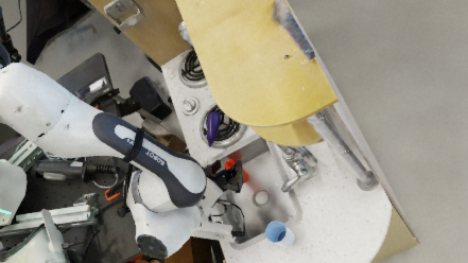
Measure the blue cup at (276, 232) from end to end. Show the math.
Actual size ≈ 6.9 cm
Endpoints: (268, 224), (290, 245)
Size in the image = √((290 − 268)² + (245 − 224)²) = 30 px
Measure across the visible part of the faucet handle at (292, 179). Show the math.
Actual size ≈ 7.4 cm
Endpoints: (282, 190), (305, 167)
Size in the image = √((305 − 282)² + (190 − 167)²) = 33 px
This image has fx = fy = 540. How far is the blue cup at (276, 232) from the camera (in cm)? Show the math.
Distance = focal length × actual size ÷ size in the image = 540 × 6.9 ÷ 30 = 124.2 cm
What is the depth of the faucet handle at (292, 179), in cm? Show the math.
Distance = focal length × actual size ÷ size in the image = 540 × 7.4 ÷ 33 = 121.1 cm
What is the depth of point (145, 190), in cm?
103.4
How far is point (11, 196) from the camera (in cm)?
133.3
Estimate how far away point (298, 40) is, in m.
0.852
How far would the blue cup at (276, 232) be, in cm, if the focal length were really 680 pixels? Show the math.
Distance = focal length × actual size ÷ size in the image = 680 × 6.9 ÷ 30 = 156.4 cm
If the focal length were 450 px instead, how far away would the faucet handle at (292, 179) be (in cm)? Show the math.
Distance = focal length × actual size ÷ size in the image = 450 × 7.4 ÷ 33 = 100.9 cm
